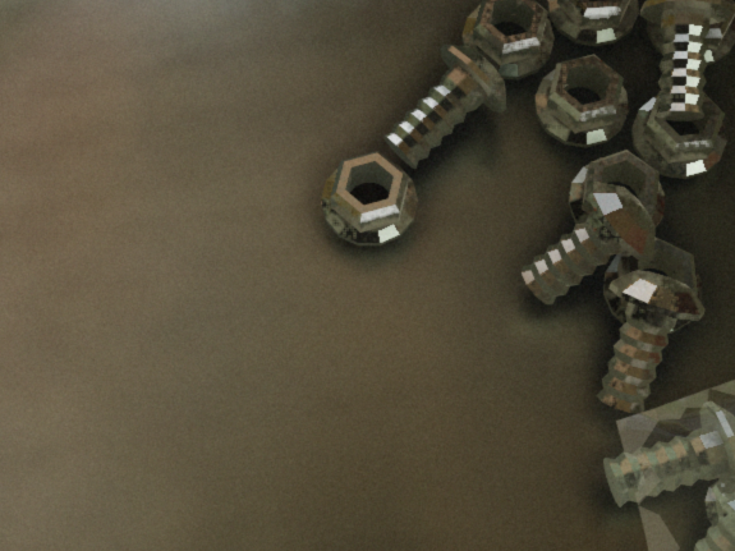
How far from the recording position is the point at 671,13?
0.160 meters

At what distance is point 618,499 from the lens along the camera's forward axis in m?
0.146

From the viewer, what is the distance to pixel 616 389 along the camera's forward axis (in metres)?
0.149

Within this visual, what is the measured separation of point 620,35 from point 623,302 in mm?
36

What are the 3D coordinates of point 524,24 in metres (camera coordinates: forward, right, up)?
(0.172, 0.019, 0.031)

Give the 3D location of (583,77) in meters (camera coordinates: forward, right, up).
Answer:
(0.167, 0.026, 0.024)

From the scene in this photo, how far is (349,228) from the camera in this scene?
6.32 inches

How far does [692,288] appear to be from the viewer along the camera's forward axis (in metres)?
0.154

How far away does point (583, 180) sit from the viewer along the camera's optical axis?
163 millimetres

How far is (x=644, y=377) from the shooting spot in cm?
14.8

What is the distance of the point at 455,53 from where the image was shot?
0.160 metres

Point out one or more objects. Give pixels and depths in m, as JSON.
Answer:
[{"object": "silver bolt", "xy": [632, 350], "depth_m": 0.148}]
